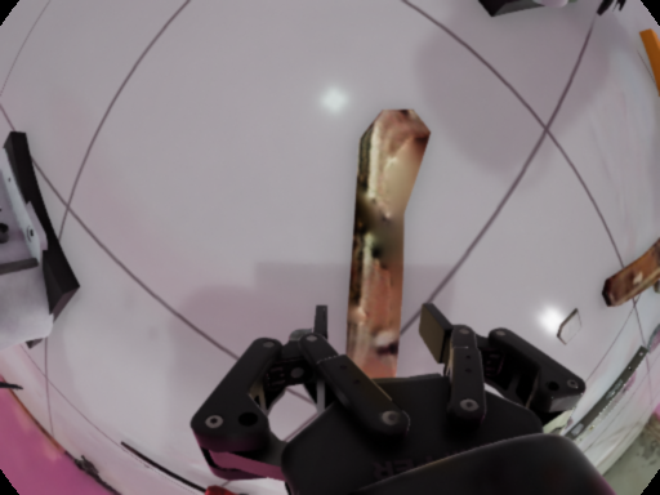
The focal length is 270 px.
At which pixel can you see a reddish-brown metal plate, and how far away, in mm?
(380, 168), 160 mm

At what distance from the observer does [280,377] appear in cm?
10.7

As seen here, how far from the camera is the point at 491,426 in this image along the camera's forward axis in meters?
0.060

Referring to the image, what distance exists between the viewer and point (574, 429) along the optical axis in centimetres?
22.9

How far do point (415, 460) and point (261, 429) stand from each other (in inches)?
1.68

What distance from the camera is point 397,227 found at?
167 millimetres

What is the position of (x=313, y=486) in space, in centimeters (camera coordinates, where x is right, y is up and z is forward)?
(-0.4, -5.6, 4.7)

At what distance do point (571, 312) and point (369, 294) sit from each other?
0.712ft

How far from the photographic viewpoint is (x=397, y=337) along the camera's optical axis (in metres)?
0.182

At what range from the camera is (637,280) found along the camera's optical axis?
6.72 inches

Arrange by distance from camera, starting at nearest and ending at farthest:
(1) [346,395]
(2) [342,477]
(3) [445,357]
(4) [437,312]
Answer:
(2) [342,477], (1) [346,395], (3) [445,357], (4) [437,312]

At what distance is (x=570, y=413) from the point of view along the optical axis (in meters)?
0.061

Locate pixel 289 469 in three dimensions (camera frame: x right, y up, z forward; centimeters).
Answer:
(-1.0, -5.7, 5.3)

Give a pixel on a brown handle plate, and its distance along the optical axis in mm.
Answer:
(627,277), 175 mm

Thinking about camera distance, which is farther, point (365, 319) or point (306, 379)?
point (365, 319)

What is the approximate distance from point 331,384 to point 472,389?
0.152 feet

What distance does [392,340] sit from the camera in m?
0.183

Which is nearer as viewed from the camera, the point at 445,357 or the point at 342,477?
the point at 342,477

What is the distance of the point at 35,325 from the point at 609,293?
58.7cm
